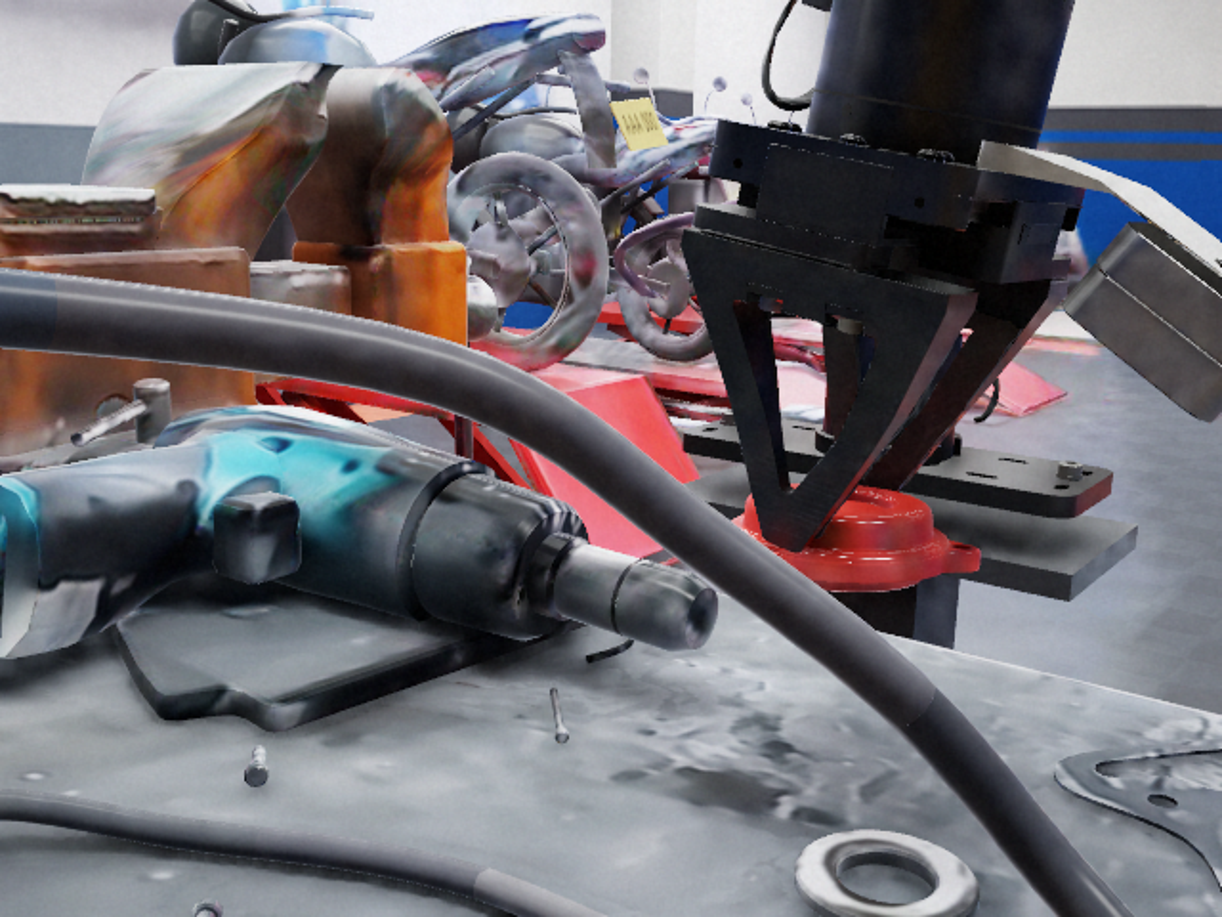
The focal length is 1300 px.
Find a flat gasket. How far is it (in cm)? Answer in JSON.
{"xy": [1198, 810], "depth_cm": 34.8}
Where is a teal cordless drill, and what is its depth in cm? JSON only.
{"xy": [285, 476], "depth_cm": 46.6}
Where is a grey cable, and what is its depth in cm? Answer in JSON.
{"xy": [1035, 851], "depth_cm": 16.5}
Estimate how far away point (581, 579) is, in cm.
41.8
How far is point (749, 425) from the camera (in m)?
0.327
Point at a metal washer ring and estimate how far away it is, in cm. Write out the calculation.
Location: (955, 900)
Edge pixels: (794, 874), (973, 874)
Apparent size = 973 − 794 = 179 px
True size ≈ 4.3 cm
Distance from the camera = focal length × true size / apparent size = 1300 × 4.3 / 179 = 31.2 cm
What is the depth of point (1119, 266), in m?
0.278
